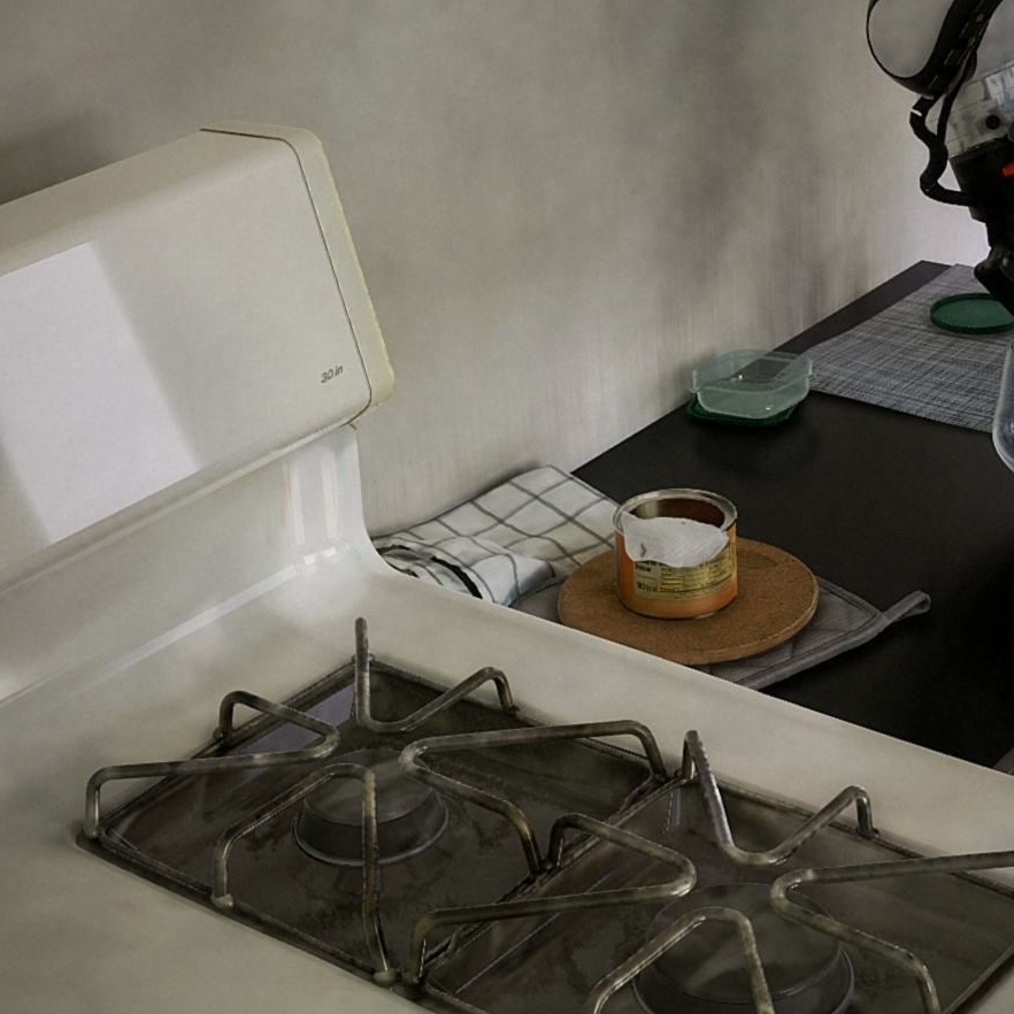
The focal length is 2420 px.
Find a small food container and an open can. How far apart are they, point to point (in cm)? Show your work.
Small food container: at (780, 385), depth ≈ 199.1 cm
Open can: at (652, 571), depth ≈ 166.2 cm
Gap in the image plane ≈ 19.3 cm
Depth gap = 199.1 - 166.2 = 32.9 cm
Total distance = √(gap in the image plane² + depth gap²) = √(19.3² + 32.9²) = 38.1 cm
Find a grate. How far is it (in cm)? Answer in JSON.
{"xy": [363, 774], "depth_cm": 118.4}
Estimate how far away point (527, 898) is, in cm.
113.8
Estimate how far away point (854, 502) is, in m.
1.874
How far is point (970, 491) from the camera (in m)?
1.879
